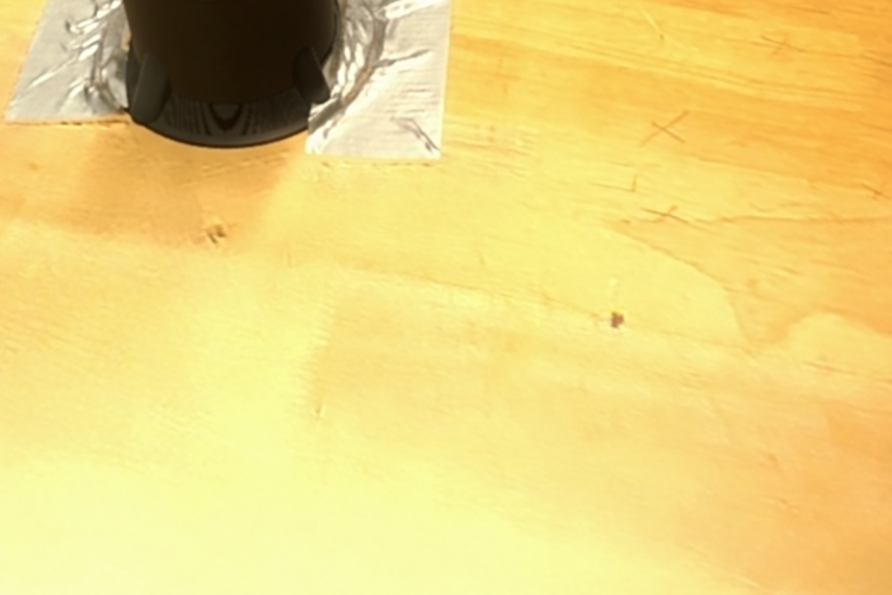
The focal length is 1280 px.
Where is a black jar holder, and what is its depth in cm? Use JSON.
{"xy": [213, 91], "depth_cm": 47.0}
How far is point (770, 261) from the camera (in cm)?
42.8
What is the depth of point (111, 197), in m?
0.462
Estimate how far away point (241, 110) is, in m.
0.474
